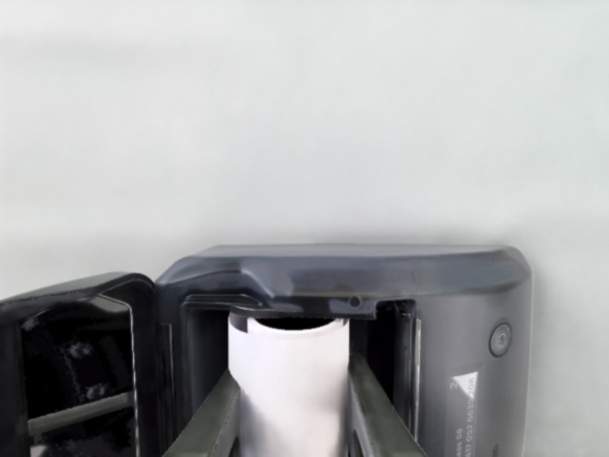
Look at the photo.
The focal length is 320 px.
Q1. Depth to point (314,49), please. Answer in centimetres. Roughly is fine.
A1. 13 cm from the camera.

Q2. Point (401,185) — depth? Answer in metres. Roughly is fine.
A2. The depth is 0.13 m.

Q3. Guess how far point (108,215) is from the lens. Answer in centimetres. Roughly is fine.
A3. It's roughly 14 cm from the lens.

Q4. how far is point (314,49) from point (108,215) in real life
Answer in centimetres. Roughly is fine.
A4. They're about 11 cm apart.

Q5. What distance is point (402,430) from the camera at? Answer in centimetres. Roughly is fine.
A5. Around 6 cm.

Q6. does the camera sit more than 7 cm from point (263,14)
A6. Yes.

